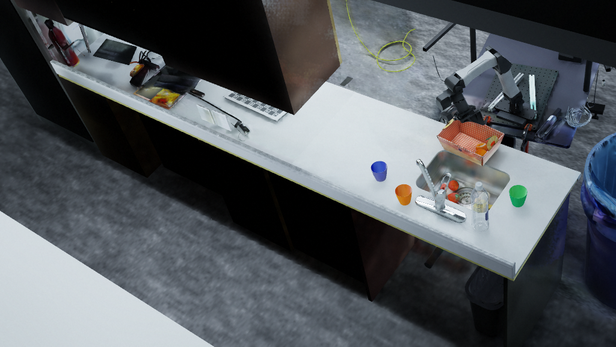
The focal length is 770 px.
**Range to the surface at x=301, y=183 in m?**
3.73

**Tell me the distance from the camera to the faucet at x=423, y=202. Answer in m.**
3.49

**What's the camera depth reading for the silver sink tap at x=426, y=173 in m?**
3.45

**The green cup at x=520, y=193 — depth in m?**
3.40

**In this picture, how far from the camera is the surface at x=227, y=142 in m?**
3.91

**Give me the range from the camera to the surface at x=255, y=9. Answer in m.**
2.95

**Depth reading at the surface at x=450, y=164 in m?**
3.75

